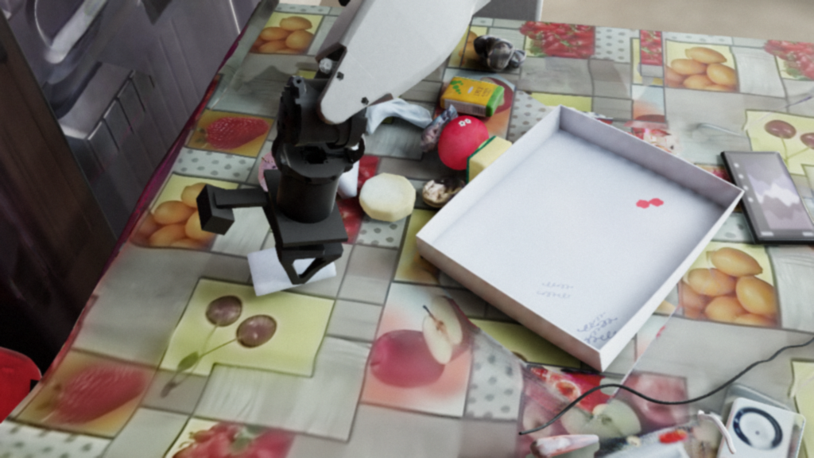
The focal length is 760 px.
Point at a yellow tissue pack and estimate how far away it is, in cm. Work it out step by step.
Location: (490, 97)
Opposite edges: (444, 91), (499, 102)
Span in pixels = √((499 − 444)² + (102 − 91)²) = 56 px
Physical span ≈ 7.8 cm
Distance from the camera = focal length × physical span ÷ span in pixels = 760 × 7.8 ÷ 56 = 105.9 cm
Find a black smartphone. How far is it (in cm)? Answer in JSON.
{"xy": [774, 209], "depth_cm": 90.1}
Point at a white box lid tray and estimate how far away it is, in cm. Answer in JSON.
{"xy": [564, 235], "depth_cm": 89.6}
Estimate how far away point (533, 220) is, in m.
0.915
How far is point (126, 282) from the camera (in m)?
0.866
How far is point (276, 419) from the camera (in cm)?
74.8
